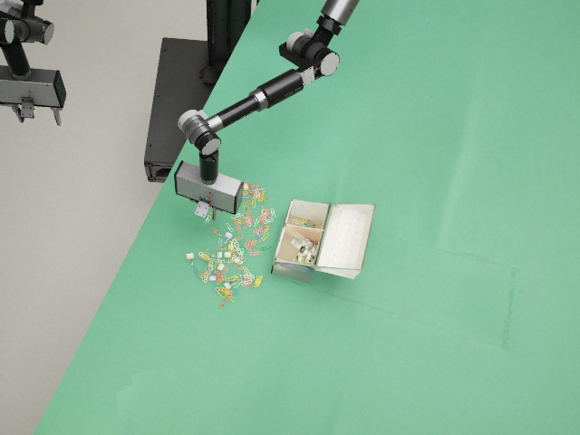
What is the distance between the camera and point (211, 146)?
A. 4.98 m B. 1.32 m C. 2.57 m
B.
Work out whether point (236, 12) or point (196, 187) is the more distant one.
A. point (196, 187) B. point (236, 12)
B.
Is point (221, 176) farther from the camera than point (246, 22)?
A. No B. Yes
A.
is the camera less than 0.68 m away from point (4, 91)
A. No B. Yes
A.
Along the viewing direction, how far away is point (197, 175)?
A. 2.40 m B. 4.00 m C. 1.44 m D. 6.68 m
C.
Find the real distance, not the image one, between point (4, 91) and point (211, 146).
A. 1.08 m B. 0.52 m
B.
